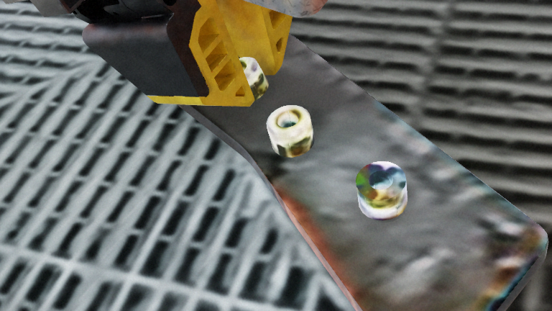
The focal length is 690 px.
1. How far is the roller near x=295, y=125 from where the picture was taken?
about 10.8 inches
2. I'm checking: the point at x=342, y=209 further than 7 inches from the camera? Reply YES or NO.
YES
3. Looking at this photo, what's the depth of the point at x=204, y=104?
about 10.5 inches
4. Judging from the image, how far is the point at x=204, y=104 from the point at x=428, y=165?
about 3.5 inches
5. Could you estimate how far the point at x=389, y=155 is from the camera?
about 10.8 inches
